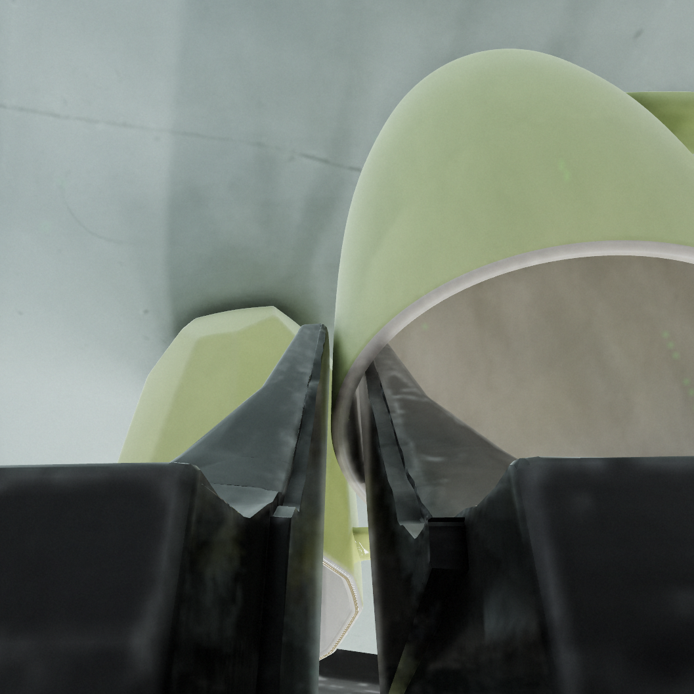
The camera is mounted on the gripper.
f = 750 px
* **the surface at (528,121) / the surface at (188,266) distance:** 17.4 cm.
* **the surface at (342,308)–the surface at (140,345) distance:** 18.6 cm.
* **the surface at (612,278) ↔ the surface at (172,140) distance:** 14.6 cm.
